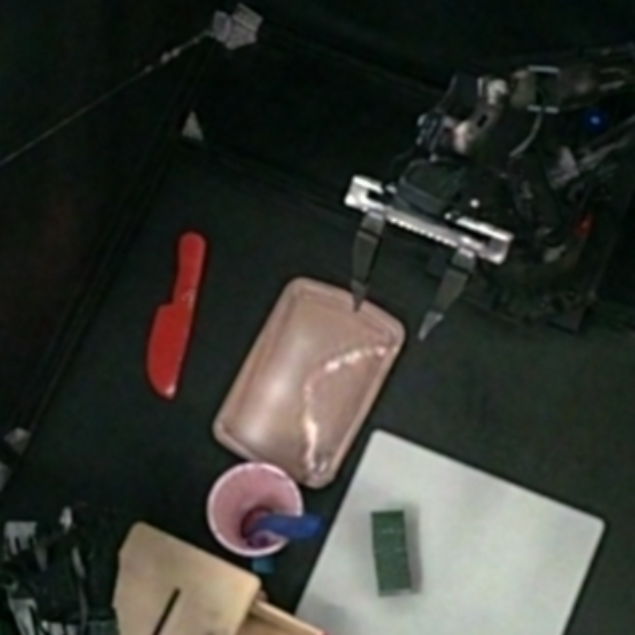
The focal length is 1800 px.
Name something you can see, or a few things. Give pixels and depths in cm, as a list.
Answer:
- pinkish tan tray [327, 382]: 204.8 cm
- red knife [164, 358]: 206.4 cm
- dark green block [380, 560]: 194.0 cm
- red cup [246, 493]: 196.3 cm

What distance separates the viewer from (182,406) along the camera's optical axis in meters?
2.050

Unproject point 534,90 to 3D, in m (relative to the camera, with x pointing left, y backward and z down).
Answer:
(-0.195, -1.613, -0.204)

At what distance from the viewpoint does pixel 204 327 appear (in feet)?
6.817

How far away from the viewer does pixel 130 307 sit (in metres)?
2.089

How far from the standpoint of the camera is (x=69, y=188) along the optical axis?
1.897 metres

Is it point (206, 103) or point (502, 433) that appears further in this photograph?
point (206, 103)

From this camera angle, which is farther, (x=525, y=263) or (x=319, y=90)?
(x=319, y=90)

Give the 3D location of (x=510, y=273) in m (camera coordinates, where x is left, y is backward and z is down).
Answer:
(-0.216, -2.006, -0.049)

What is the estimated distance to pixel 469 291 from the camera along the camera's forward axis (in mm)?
2036

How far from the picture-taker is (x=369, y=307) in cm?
206.1

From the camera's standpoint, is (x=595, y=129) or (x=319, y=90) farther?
(x=319, y=90)

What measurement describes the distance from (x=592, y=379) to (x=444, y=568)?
276mm

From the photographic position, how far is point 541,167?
6.354ft

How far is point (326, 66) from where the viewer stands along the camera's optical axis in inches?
85.24

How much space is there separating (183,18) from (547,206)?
471 millimetres

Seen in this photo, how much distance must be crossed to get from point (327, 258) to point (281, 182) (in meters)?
0.106

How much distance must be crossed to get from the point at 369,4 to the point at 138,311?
44.2cm
